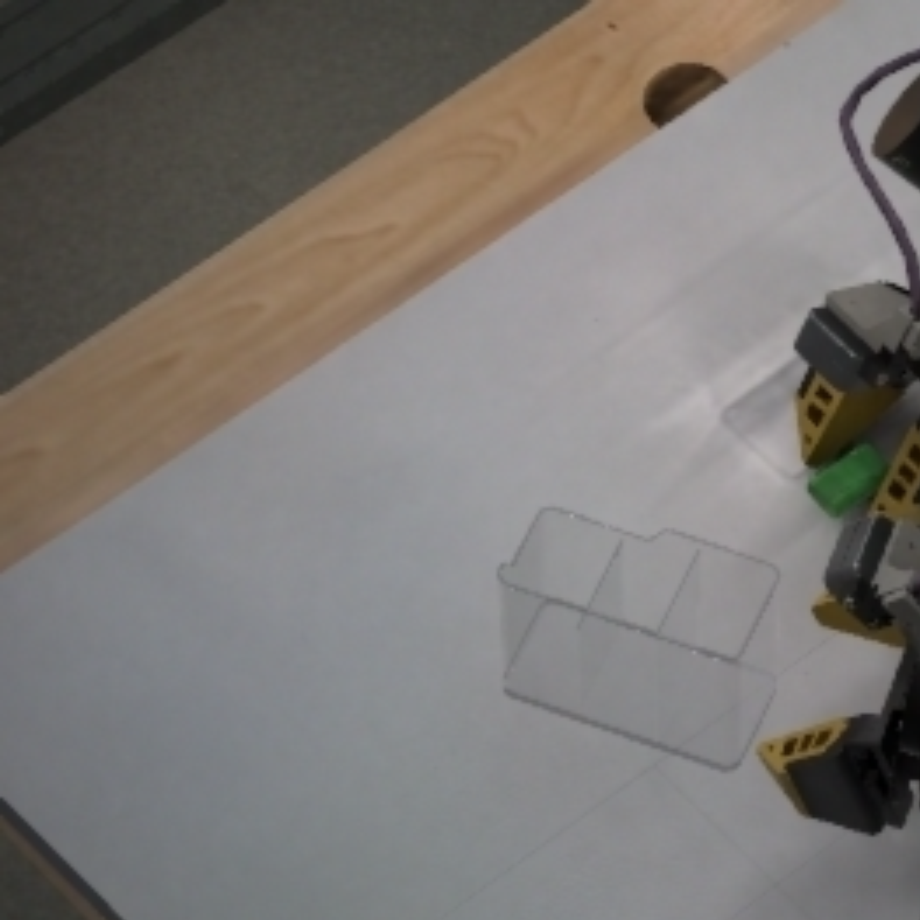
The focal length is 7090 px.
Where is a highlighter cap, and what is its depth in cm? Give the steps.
Position in the image: (865, 473)
Opposite edges: (818, 503), (882, 458)
Size in the image = √((882 - 818)² + (503 - 458)²) = 78 px
Actual size ≈ 4.2 cm
Distance from the camera = focal length × actual size / size in the image = 7090 × 4.2 / 78 = 381.8 cm
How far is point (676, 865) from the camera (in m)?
3.465
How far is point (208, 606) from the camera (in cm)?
354.4
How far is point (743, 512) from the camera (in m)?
3.585
